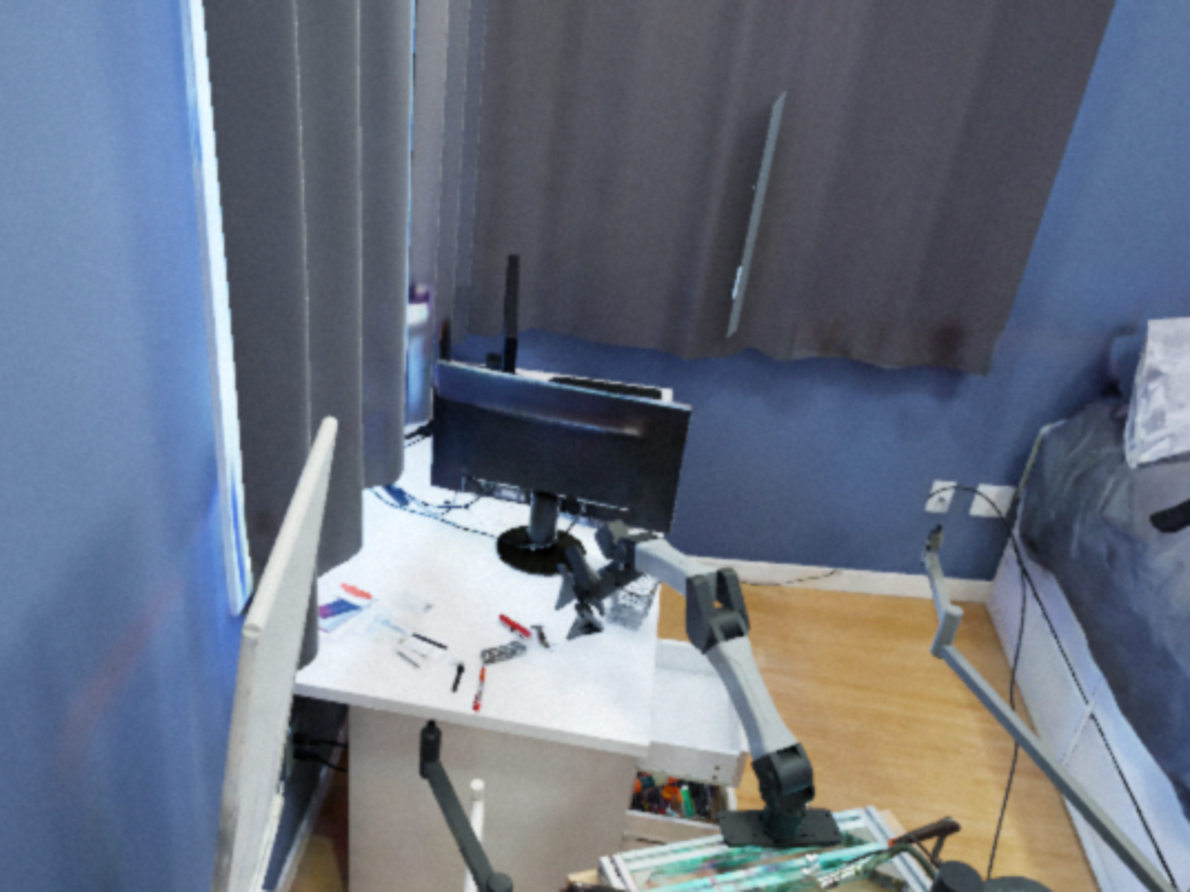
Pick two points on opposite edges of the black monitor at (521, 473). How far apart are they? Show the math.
Real size ~ 56.3 cm
Opposite edges: (430, 457), (676, 501)
Size in the image = sqrt((676 - 430)**2 + (501 - 457)**2) = 250 px
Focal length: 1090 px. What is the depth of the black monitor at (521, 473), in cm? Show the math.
Depth = focal length * real size / size in the image = 1090 * 56.3 / 250 = 245.5 cm
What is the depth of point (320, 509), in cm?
128.1
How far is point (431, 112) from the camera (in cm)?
242.5
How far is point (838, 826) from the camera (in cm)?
182.4
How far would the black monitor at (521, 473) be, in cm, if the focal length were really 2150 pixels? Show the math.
Depth = focal length * real size / size in the image = 2150 * 56.3 / 250 = 484.2 cm
